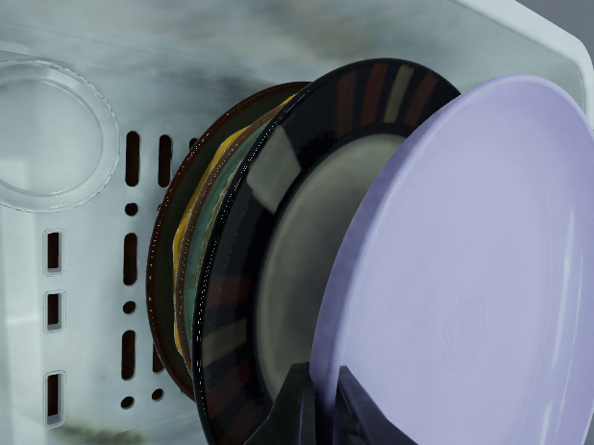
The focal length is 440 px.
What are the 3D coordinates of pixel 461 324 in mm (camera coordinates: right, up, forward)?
(68, -42, 181)

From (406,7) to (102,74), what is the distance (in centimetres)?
15.5

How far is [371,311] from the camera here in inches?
5.69

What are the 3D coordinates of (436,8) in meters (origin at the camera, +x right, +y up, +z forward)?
(0.058, 0.088, 0.182)

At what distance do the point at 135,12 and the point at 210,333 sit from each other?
5.44 inches

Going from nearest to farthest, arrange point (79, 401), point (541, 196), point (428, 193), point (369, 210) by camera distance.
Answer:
point (369, 210) < point (428, 193) < point (541, 196) < point (79, 401)

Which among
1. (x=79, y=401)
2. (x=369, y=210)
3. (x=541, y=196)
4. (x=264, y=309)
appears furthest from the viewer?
(x=79, y=401)

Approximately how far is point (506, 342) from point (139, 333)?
20.0 cm

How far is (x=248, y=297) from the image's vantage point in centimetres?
17.0

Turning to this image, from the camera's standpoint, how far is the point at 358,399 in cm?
9.9

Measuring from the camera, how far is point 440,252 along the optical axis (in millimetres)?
166

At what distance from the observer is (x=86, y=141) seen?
23.6cm

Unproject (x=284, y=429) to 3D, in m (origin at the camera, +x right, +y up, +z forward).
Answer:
(-0.002, -0.039, 0.082)

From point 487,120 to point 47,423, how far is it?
0.264 meters

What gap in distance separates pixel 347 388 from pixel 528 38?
195 millimetres

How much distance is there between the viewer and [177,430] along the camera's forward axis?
28.0cm

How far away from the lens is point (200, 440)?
0.277m

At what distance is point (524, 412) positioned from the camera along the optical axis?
0.222 metres

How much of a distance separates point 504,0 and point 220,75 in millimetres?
156

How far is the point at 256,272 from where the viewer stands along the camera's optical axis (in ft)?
0.564

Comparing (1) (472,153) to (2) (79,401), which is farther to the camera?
(2) (79,401)

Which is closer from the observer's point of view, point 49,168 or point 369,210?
point 369,210
